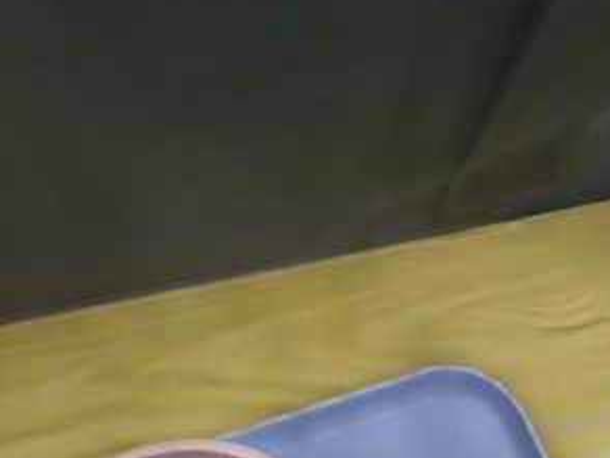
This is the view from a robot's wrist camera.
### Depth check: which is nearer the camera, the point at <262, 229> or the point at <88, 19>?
point at <88, 19>

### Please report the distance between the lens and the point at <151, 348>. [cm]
25.5

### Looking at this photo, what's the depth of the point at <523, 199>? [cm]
23.3

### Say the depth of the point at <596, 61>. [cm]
13.2

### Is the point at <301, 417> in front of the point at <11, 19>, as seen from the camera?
No.

